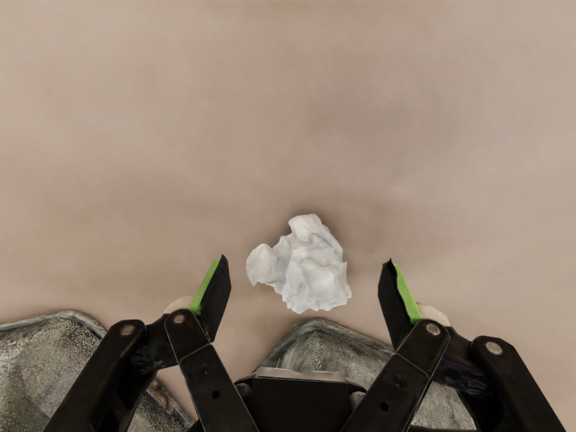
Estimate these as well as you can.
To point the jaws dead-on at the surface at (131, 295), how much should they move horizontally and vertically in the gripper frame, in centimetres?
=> Left by 14.1cm / down by 6.1cm.
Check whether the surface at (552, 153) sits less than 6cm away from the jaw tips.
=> Nope.
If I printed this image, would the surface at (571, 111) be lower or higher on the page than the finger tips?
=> Higher.
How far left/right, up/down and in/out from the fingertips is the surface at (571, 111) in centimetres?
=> Right by 12.7cm / up by 8.4cm / forward by 1.9cm.
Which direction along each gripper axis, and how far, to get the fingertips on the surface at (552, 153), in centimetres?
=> Right by 12.7cm / up by 6.4cm / forward by 1.9cm.
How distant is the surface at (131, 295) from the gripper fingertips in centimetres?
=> 15.5cm.
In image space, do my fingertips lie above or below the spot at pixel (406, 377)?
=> Above.
